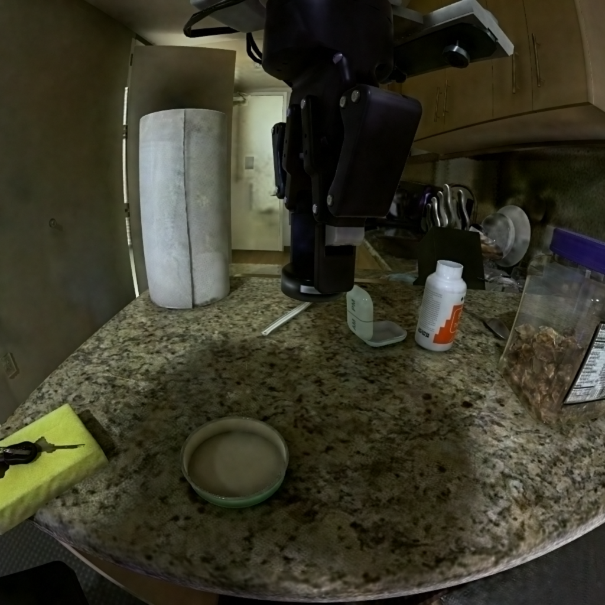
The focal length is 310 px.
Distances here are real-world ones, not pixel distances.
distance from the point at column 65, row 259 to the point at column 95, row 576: 65.2 inches.
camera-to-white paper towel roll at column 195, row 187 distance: 14.6 inches.
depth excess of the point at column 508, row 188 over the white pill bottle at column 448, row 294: 30.5 inches.
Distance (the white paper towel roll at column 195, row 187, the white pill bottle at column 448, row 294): 13.4 inches.
